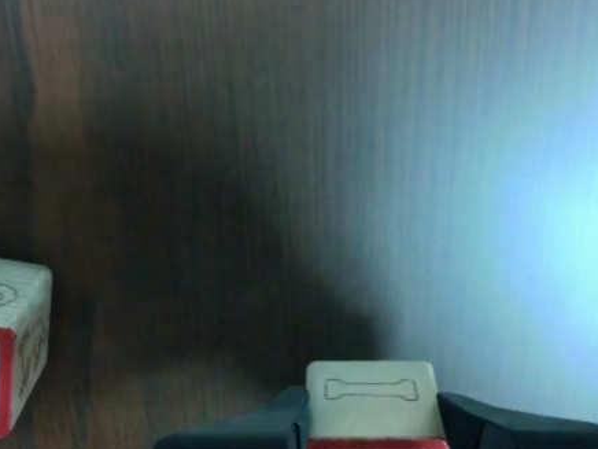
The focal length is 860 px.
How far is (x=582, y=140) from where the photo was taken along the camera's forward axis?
199mm

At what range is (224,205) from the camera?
8.17 inches

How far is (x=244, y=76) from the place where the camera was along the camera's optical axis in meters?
0.20

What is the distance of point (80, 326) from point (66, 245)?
2.3 centimetres

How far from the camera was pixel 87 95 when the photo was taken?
19.7cm

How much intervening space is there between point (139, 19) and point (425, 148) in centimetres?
7.1

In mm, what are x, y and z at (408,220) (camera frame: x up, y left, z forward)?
(1, -27, 208)

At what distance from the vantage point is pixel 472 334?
0.22 meters

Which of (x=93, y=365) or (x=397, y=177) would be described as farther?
(x=93, y=365)

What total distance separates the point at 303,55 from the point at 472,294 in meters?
0.07

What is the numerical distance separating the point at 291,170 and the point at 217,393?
66 millimetres

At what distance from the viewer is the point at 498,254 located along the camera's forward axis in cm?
21.2

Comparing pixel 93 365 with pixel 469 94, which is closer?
pixel 469 94

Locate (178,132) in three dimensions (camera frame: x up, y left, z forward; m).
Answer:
(0.021, 0.028, 0.200)

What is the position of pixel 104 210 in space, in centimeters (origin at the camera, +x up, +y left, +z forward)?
(0.3, 4.7, 20.9)

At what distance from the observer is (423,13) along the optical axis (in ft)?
0.62

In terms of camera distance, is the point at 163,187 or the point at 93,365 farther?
the point at 93,365

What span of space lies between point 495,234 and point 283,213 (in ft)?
0.17

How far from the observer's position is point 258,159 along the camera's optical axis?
7.98 inches

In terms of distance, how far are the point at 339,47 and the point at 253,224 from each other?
48mm

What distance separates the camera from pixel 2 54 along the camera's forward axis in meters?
0.19
